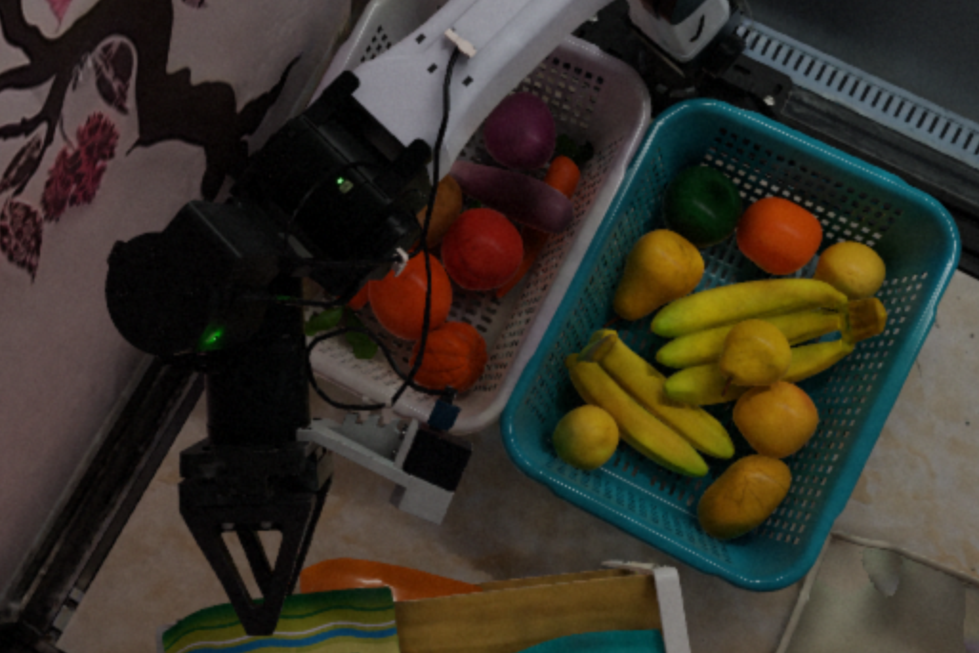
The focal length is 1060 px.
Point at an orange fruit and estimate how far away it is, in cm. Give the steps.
Position in the image: (789, 228)
Endpoints: (744, 213), (810, 257)
Size in pixels = √((810 - 744)² + (257 - 213)²) = 79 px
Physical size ≈ 6.7 cm
Distance = focal length × physical size / size in pixels = 1060 × 6.7 / 79 = 89.9 cm
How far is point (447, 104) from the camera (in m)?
0.524
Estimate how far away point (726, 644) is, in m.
0.912
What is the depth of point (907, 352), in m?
0.835
